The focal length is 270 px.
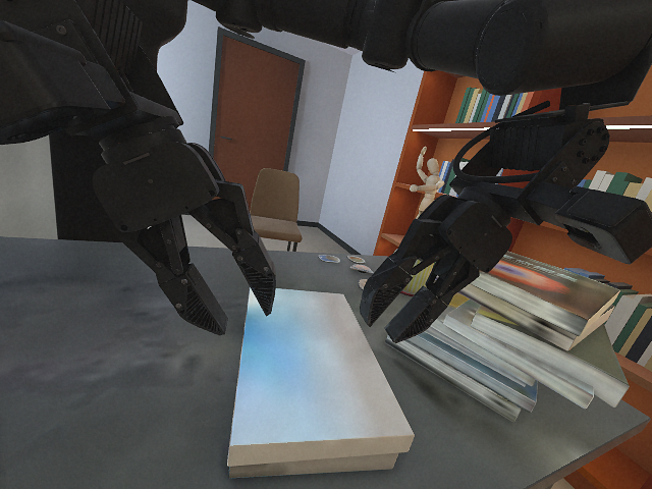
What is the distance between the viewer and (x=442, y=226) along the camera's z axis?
0.858 feet

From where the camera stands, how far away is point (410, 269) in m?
0.275

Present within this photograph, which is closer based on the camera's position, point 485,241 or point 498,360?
point 485,241

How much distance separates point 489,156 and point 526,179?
2.87 inches

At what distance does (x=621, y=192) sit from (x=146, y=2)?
5.204 ft

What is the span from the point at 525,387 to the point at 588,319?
0.395ft

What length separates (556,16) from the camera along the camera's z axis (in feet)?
0.674

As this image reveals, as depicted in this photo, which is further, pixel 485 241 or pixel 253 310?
pixel 253 310

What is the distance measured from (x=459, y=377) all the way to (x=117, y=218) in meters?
0.421

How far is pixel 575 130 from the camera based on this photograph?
231mm

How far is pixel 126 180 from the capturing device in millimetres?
186

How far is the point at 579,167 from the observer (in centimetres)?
23.5

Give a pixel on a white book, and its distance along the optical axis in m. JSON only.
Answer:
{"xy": [297, 359], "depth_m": 0.283}

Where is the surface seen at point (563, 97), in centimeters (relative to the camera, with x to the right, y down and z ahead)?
(26.3, -16.3, 29.8)

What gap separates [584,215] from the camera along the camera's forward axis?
0.178 m

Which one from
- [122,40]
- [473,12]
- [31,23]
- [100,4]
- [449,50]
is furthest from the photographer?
[449,50]

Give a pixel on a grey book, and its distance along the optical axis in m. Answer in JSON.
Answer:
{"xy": [495, 398], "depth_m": 0.339}

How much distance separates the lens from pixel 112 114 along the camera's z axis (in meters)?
0.155

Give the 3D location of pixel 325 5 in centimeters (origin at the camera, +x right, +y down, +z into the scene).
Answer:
(-0.1, -38.9, 43.9)
